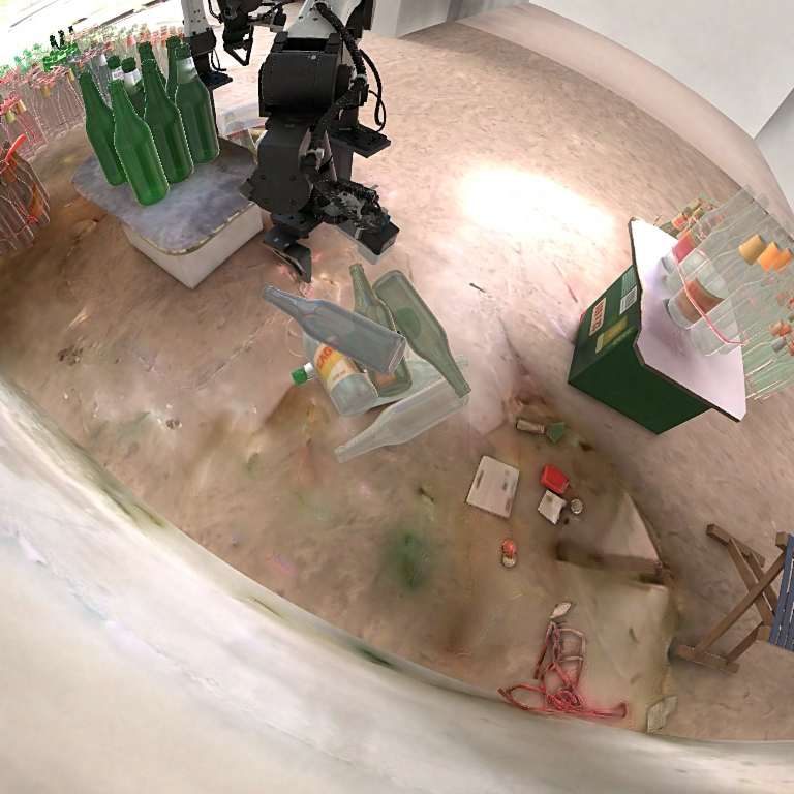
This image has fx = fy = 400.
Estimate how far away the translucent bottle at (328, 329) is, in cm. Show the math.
True span ~ 6.8 cm
Opposite edges: (322, 343), (341, 306)
Span in pixels = sqrt((341 - 322)**2 + (343 - 306)**2) = 42 px
Distance from the camera = focal length * true span / span in pixels = 400 * 6.8 / 42 = 64.8 cm
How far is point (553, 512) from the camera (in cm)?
75.2
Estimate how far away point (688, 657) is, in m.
0.645
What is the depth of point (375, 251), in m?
0.411
